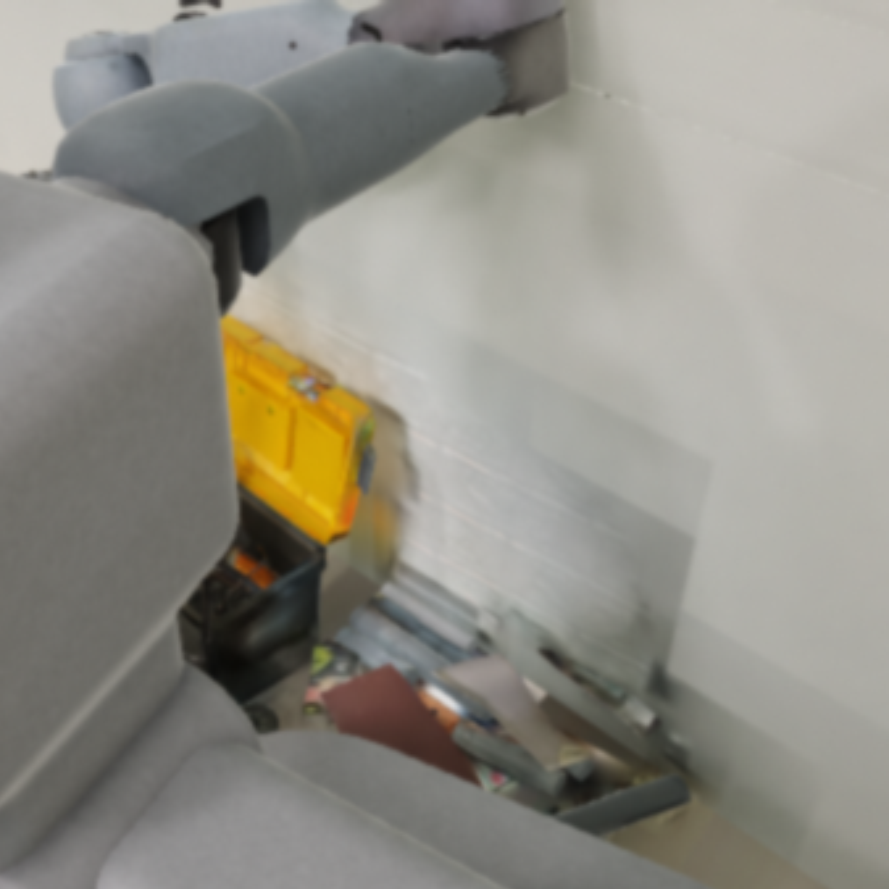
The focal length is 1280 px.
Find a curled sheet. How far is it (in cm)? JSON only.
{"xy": [558, 750], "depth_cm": 135.5}
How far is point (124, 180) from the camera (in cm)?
69.1
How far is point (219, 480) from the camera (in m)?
0.70
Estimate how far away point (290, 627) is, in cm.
143.3
